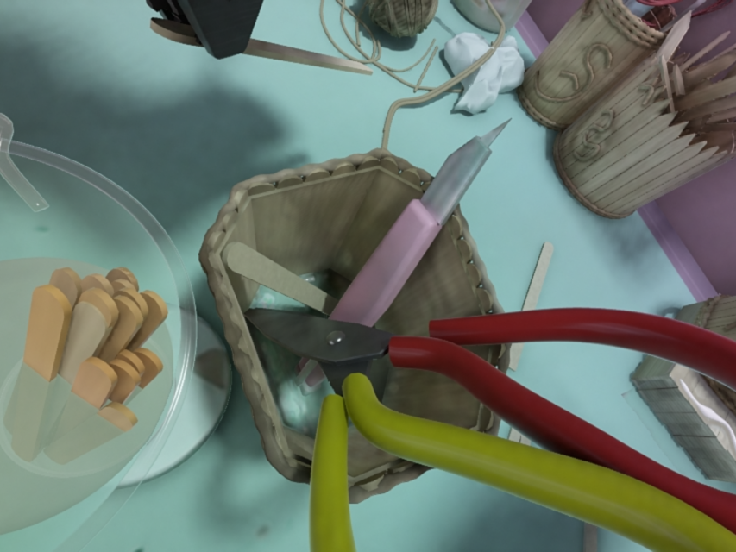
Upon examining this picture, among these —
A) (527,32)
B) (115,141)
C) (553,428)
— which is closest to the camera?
(553,428)

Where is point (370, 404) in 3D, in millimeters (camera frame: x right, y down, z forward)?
(1, 35, 97)

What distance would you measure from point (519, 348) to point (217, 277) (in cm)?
21.5

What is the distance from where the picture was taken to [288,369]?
0.653ft

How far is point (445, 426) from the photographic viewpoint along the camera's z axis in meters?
0.083

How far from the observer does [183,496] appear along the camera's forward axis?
17.1cm

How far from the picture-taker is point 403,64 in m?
0.318

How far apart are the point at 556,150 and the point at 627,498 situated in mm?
344

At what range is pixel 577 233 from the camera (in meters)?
0.315

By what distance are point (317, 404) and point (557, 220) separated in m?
0.255

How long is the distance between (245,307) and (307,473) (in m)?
0.114

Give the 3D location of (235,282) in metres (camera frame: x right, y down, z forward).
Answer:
(-0.054, 0.003, 0.152)

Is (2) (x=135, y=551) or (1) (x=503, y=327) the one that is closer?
(1) (x=503, y=327)

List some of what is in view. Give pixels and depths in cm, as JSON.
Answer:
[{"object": "pink craft knife", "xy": [394, 246], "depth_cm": 14.1}, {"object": "popsicle stick holder", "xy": [644, 141], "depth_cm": 26.6}, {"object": "wooden craft stick", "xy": [52, 314], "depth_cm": 9.5}]

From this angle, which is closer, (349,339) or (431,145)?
(349,339)

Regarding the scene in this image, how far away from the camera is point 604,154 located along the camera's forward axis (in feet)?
0.962

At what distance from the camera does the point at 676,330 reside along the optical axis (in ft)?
0.286

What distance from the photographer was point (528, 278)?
28.0 centimetres
